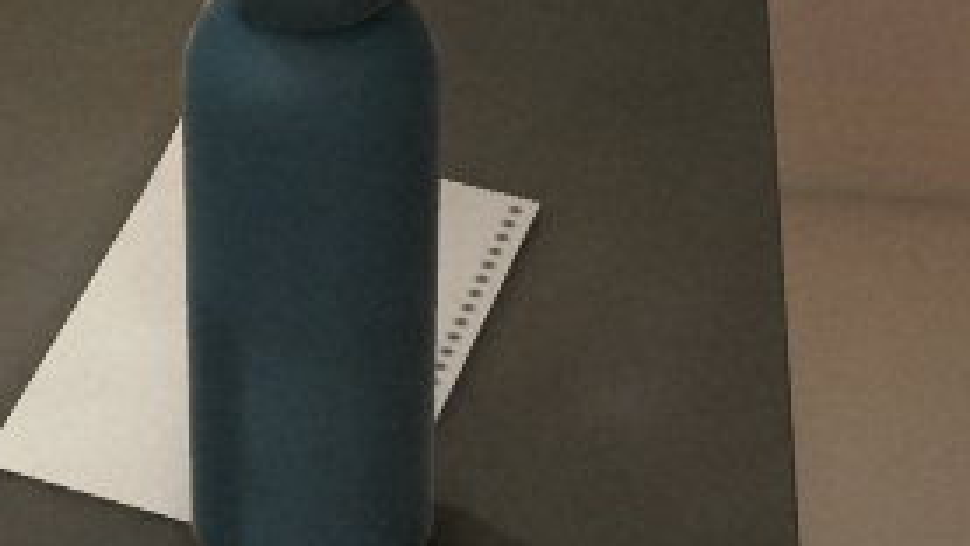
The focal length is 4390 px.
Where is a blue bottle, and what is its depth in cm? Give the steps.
Location: (327, 400)
Edges: (186, 292), (437, 292)
Size in the image = 437 - 186 = 251 px
Real size ≈ 6.8 cm
Depth = focal length · real size / size in the image = 4390 · 6.8 / 251 = 118.9 cm
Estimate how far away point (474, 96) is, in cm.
143.6
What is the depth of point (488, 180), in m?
1.399
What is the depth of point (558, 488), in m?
1.279
